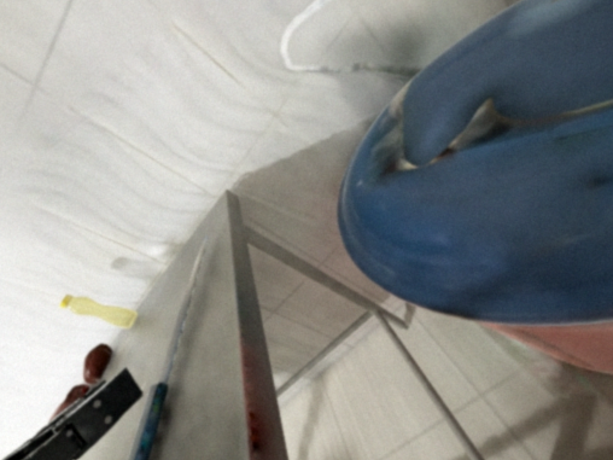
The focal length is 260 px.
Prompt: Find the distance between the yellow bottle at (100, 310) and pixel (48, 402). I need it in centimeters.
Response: Looks like 61.2 cm.

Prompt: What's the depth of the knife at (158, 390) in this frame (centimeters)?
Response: That's 30.1 cm.

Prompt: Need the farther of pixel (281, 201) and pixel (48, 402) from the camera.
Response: Pixel (48, 402).

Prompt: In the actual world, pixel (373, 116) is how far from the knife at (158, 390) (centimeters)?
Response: The distance is about 69.9 cm.

